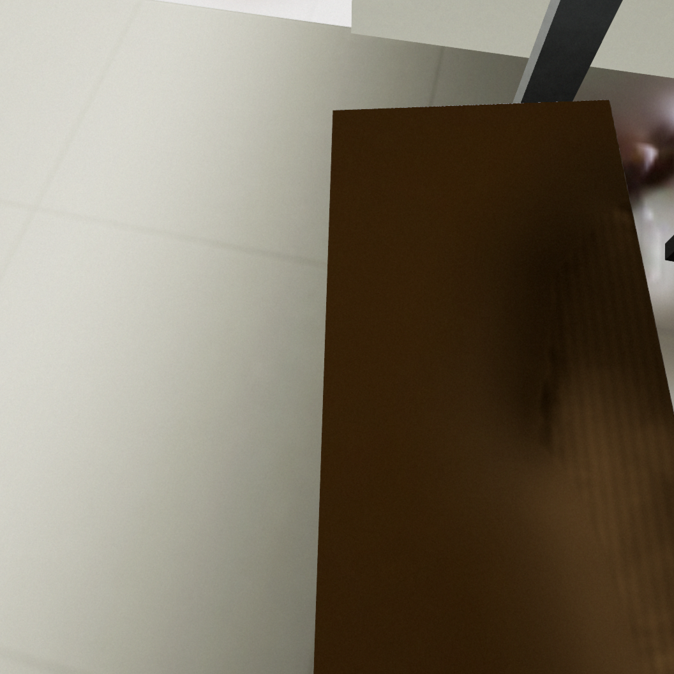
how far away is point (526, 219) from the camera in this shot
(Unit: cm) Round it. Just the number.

40

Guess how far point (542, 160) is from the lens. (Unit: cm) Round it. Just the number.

42

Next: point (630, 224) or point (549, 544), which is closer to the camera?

point (549, 544)

